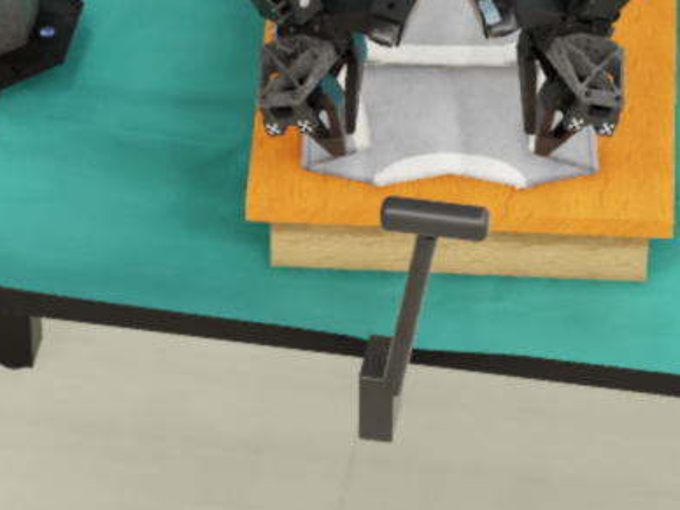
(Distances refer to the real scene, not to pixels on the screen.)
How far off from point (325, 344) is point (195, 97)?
33.6 cm

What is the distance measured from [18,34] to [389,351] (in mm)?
548

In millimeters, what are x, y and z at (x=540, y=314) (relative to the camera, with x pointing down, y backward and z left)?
(52, -4283, -174)

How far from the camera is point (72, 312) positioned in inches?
169.71

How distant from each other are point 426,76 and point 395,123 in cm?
7.1

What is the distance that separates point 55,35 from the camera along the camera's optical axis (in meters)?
4.52

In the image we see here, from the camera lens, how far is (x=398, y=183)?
427.7cm

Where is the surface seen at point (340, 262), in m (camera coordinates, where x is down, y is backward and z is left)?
(0.006, -4.321, -0.001)

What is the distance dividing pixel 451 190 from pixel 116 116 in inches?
14.72

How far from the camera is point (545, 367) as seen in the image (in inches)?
167.38

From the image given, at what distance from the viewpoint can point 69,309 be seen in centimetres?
430.9

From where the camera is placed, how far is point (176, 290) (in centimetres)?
430.6

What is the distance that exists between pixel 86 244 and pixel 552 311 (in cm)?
41.7

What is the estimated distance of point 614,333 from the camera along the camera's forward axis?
13.992 feet

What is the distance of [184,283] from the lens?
4.31 m

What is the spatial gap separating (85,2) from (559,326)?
0.62 meters

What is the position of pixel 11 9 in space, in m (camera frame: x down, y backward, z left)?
(-0.223, -4.476, 0.298)

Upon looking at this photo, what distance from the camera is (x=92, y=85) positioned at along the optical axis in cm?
451.7
